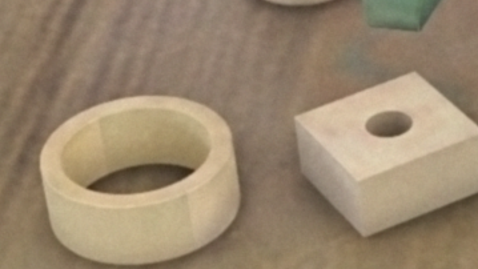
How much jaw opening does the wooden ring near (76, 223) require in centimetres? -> 4.0 centimetres
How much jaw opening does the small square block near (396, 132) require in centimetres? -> 3.6 centimetres
